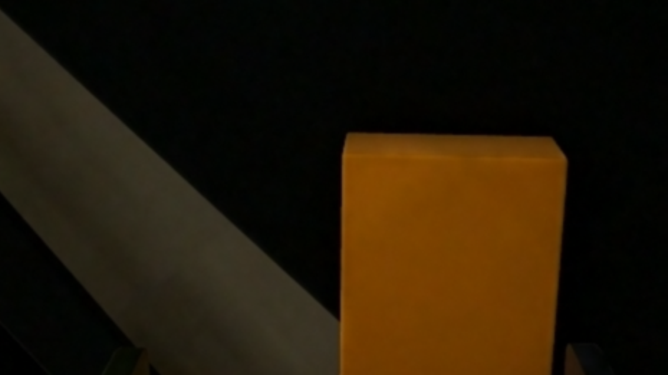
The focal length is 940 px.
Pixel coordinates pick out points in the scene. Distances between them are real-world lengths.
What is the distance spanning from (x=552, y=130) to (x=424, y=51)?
0.038m

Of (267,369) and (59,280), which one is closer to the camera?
(59,280)

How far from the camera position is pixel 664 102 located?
0.230 m

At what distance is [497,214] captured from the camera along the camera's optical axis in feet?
0.715

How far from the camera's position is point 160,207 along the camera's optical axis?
0.682 metres

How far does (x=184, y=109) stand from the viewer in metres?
0.238

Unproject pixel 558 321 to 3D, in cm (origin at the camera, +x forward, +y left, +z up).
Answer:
(24.9, -6.0, -3.6)

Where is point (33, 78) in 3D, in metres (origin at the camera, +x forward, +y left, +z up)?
(0.660, 0.211, 0.077)

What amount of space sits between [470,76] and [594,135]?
35 mm

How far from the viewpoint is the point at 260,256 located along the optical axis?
0.688 m

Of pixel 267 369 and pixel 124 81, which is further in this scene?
pixel 267 369

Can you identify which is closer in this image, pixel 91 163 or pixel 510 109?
pixel 510 109

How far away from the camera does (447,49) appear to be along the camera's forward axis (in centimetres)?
23.0

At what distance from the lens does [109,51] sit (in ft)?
0.771

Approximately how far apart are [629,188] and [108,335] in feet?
1.364

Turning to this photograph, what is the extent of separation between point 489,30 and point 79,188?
50.7cm

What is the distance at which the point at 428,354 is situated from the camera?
0.752 ft
